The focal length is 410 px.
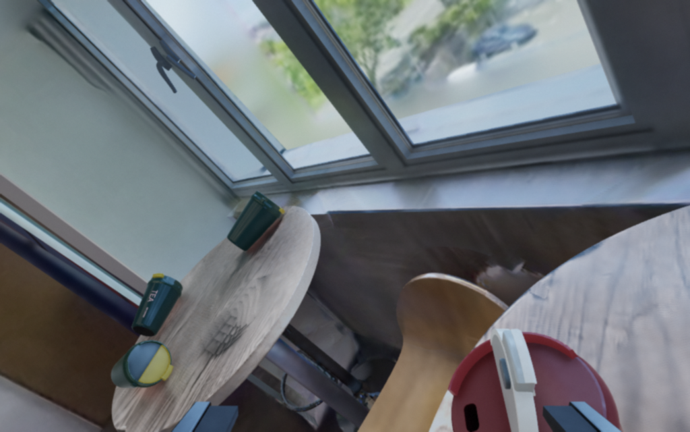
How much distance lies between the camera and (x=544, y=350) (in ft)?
0.777

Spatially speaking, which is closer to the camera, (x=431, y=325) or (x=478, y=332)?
(x=478, y=332)

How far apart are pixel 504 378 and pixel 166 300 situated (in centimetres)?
98.8

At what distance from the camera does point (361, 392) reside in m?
1.761

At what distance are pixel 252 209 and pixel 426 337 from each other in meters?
0.498

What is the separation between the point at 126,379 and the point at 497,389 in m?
0.777

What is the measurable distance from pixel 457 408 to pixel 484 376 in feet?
0.081

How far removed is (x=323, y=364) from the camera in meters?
1.661

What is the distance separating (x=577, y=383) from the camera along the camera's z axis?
214mm

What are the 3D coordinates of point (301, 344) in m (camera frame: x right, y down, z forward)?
(-0.169, 0.501, 1.593)

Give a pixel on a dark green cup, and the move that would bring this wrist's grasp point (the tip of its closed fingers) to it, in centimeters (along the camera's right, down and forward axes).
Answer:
(150, 313), offset (-48.5, 17.8, 86.7)

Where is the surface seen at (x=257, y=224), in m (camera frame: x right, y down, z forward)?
(-0.214, 0.020, 0.992)

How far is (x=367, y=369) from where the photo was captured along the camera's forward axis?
191.6cm

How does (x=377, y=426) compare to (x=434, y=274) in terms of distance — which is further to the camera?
(x=377, y=426)

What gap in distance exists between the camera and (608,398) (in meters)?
0.205

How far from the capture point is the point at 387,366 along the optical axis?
1862 mm

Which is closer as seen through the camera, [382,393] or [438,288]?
[438,288]

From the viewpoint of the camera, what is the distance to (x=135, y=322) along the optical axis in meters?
0.981
